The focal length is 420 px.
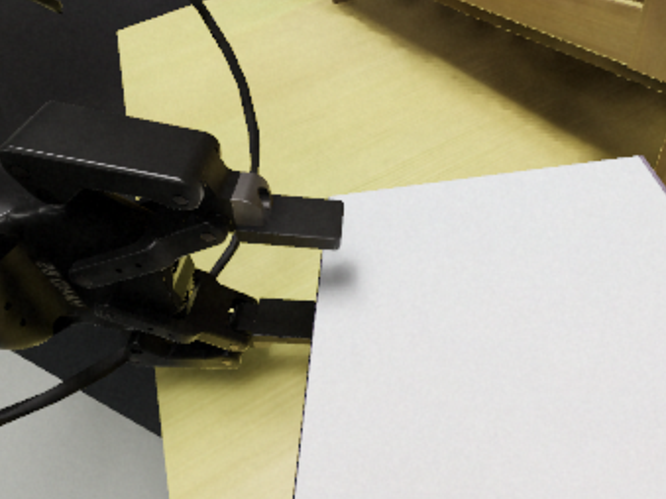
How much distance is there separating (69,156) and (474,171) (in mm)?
264

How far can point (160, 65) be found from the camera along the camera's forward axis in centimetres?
62.6

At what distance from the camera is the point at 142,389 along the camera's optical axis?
949mm

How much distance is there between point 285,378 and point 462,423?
0.133 metres

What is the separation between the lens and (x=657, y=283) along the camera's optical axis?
14.4cm

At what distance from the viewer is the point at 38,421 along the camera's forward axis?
1.218 metres

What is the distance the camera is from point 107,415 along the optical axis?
46.05 inches

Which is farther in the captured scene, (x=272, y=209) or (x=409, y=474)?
(x=272, y=209)

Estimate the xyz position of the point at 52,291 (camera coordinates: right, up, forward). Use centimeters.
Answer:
(-11.4, -1.6, 19.3)

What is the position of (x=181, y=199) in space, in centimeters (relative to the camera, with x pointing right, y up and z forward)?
(-4.7, 1.7, 14.1)

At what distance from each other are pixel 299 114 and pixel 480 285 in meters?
0.328

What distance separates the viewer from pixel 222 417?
0.806ft

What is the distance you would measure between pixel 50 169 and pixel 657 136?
1.207ft

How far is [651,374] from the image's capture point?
0.127m

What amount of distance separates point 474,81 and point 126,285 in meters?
0.359

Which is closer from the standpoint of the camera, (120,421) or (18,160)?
(18,160)

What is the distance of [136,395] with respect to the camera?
954 mm

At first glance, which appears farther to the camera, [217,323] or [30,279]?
[217,323]

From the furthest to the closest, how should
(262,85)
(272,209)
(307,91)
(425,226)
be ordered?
(262,85), (307,91), (425,226), (272,209)

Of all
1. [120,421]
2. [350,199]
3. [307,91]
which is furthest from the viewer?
[120,421]

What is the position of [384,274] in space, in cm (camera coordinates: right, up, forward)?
(2.3, -1.0, 18.3)

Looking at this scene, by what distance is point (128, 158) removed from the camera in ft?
0.451

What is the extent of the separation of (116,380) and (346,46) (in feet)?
2.520
